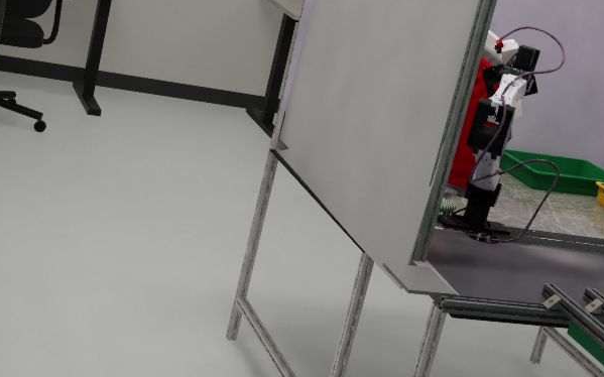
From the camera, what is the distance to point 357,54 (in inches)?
132.94

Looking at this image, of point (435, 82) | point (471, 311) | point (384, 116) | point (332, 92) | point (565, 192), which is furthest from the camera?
point (565, 192)

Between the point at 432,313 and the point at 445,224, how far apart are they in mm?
489

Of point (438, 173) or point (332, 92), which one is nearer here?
point (438, 173)

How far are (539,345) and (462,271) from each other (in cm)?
173.3

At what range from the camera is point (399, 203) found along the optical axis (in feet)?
9.77

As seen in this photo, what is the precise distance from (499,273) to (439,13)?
647mm

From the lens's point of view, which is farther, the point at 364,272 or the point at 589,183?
the point at 589,183

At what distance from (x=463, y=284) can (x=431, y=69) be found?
1.747 feet

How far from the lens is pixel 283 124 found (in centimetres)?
385.0

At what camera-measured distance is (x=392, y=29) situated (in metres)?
3.18

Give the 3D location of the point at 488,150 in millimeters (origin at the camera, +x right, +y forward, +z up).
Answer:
(458, 2987, 93)

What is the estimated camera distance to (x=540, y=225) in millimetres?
3457

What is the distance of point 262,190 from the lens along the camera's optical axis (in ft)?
12.96

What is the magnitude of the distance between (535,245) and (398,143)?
0.50 meters

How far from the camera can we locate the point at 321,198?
3.46m

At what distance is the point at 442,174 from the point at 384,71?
1.528 ft

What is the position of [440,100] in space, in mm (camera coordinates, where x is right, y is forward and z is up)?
(326, 2869, 208)

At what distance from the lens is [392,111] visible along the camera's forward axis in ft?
10.18

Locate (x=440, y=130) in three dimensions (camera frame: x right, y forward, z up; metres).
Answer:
(0.323, 2.844, 0.136)

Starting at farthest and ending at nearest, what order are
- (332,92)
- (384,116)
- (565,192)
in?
(565,192) → (332,92) → (384,116)

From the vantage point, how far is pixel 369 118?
3.23 m

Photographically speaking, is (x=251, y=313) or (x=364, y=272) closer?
(x=364, y=272)
